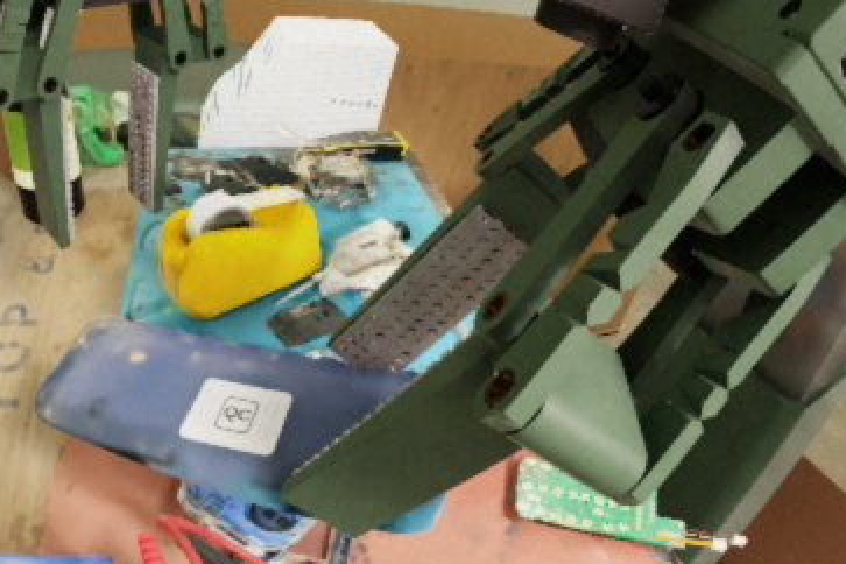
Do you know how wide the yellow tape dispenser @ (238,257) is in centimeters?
7.2 cm.

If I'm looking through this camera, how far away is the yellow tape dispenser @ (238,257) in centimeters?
35.7 cm.

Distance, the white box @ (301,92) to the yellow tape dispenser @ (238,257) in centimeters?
26.4 cm.

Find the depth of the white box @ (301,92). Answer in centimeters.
58.0 cm.

